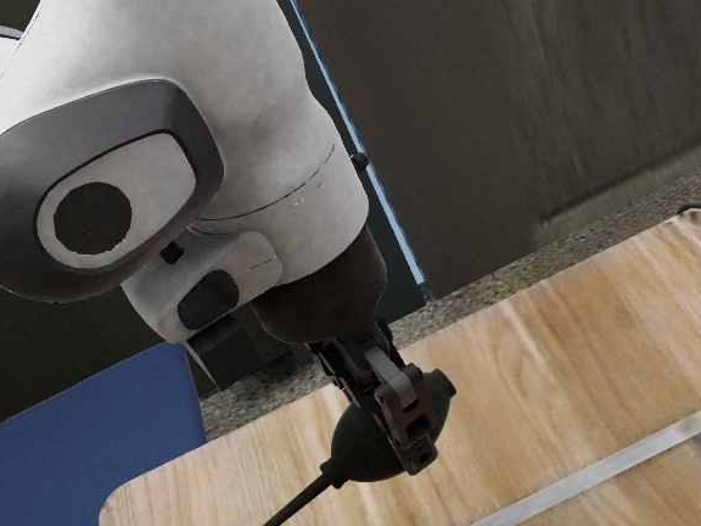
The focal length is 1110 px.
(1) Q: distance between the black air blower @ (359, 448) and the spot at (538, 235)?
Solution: Estimated: 1.78 m.
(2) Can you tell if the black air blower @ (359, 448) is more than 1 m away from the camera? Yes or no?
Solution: No
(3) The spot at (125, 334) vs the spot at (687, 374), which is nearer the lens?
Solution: The spot at (687, 374) is in front.
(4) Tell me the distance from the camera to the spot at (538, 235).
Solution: The camera is 2.37 m from the spot at (538, 235).
